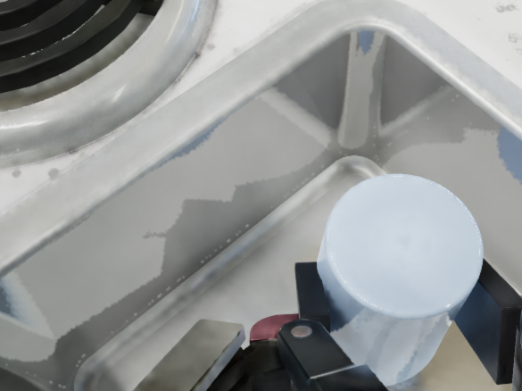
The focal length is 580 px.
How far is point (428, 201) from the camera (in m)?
0.14
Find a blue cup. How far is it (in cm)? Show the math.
Location: (397, 287)
Edges: (324, 233), (458, 312)
Size in pixels = √((458 - 324)² + (312 - 233)²) = 156 px
Physical size ≈ 3.7 cm
Depth = focal length × physical size / size in pixels = 580 × 3.7 / 156 = 13.8 cm
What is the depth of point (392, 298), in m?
0.13
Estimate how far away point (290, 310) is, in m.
0.22
